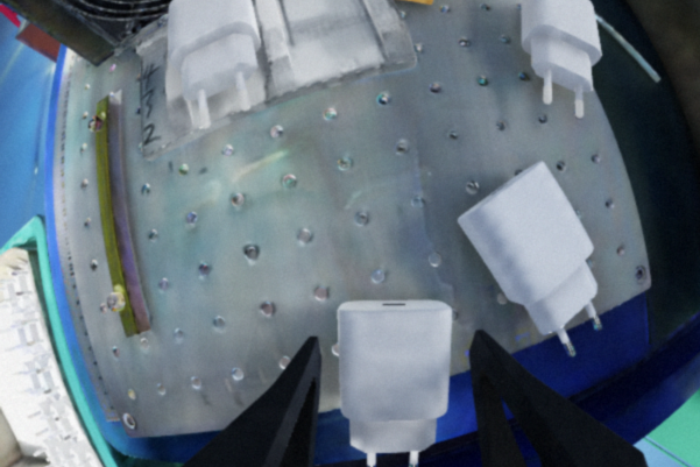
<question>How far is the fingertip position from the spot at (195, 122)? Use a full sentence.</question>
<answer>From the fingertips, the distance to the spot at (195, 122) comes to 0.133 metres.</answer>
<question>Need to know: does aligning with the spot at (117, 315) require a leftward move of the jaws? Return a boolean.</question>
<answer>true</answer>
<question>Does the spot at (140, 176) lie left or right of the jaws? Use a full sentence.</question>
<answer>To center on the spot at (140, 176), the arm must translate left.</answer>
<question>How far forward of the tool tip is the spot at (140, 176), along the tool axis? Use a full sentence.</question>
<answer>Moving straight along its axis, the tool tip reaches the level of the spot at (140, 176) after 0.055 metres.</answer>
<question>What depth does the camera see the spot at (117, 315) at? Use a full sentence.</question>
<answer>In camera coordinates, the spot at (117, 315) has a depth of 0.133 metres.</answer>
